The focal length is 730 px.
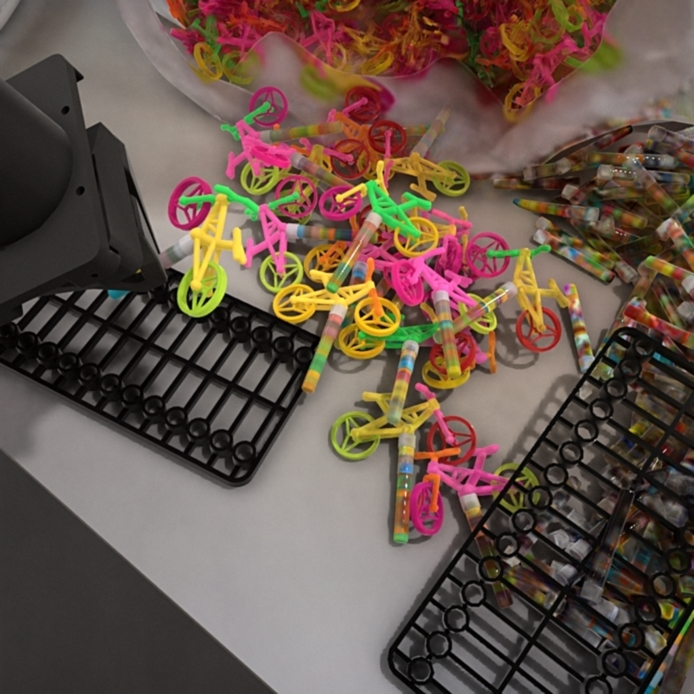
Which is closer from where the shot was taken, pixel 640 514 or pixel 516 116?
pixel 640 514

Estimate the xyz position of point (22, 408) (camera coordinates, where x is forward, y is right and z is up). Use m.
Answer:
(0.420, -0.187, -0.035)

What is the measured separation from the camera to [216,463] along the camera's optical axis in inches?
16.12

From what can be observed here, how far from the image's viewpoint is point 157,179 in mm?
515

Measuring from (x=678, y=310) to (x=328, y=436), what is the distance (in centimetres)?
22.6

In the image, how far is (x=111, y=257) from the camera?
0.888ft

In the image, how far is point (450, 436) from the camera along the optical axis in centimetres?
40.5

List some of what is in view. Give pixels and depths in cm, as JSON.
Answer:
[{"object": "black grid tray", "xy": [136, 405], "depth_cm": 41.5}, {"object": "yellow toy bicycle", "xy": [195, 239], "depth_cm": 35.6}]

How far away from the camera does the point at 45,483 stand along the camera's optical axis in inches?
15.66

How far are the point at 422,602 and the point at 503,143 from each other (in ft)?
1.096

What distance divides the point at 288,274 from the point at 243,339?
5.5 centimetres

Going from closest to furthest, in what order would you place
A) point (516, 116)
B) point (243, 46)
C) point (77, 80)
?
point (77, 80)
point (516, 116)
point (243, 46)

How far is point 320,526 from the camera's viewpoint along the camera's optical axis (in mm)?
394

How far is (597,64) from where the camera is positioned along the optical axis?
483 mm

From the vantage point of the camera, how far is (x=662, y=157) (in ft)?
1.605

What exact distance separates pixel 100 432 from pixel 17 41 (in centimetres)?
35.7

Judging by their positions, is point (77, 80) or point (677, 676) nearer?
point (77, 80)

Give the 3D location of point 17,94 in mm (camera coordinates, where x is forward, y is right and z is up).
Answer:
(261, -118, 90)
